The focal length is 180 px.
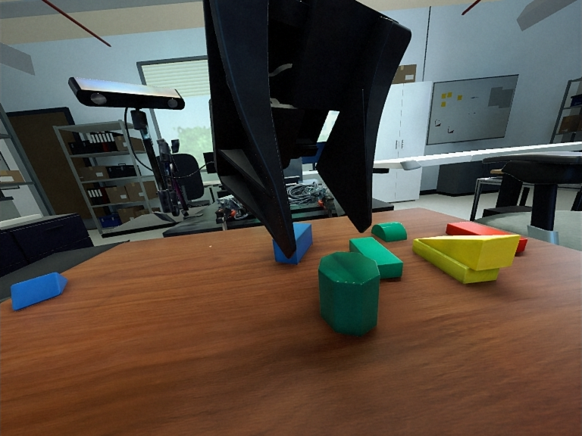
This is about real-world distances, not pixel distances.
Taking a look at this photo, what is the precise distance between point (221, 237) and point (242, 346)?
8.68 inches

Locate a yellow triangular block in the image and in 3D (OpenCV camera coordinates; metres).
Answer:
(476, 247), at (0.142, 0.022, 0.134)

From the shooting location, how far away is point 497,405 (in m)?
0.076

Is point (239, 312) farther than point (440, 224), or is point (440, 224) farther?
point (440, 224)

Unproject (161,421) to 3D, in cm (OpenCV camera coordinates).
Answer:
(-6.1, 9.5, 8.2)

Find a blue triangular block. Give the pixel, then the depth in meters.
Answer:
(43, 287), 0.183 meters

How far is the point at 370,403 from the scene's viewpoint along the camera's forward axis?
0.081 m

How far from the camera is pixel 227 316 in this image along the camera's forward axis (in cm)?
13.7

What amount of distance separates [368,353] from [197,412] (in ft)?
0.304

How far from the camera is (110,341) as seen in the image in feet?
0.413

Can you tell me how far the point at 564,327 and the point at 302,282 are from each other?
0.166m

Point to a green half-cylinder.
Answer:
(393, 235)

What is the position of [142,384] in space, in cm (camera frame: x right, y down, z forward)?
(-8.3, 9.3, 9.7)

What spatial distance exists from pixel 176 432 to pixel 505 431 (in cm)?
13.6

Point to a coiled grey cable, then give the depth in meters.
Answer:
[309, 194], 0.523 meters

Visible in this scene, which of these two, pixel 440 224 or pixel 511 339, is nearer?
pixel 511 339

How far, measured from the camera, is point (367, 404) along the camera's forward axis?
0.264 ft

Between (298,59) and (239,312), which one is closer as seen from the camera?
(298,59)

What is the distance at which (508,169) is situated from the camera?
0.530m

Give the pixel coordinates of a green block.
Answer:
[349, 300]

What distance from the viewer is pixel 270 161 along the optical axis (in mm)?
85

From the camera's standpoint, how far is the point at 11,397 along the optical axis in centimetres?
9.7
